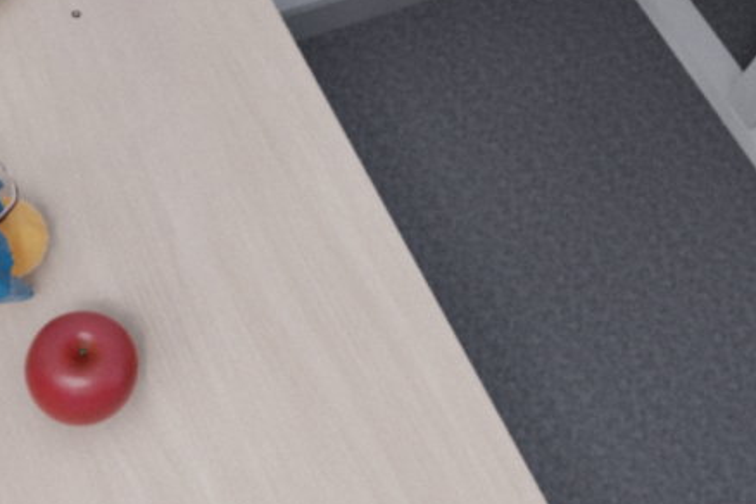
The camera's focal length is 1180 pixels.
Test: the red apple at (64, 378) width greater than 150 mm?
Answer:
no
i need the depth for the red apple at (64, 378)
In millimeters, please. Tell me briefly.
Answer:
About 762 mm.
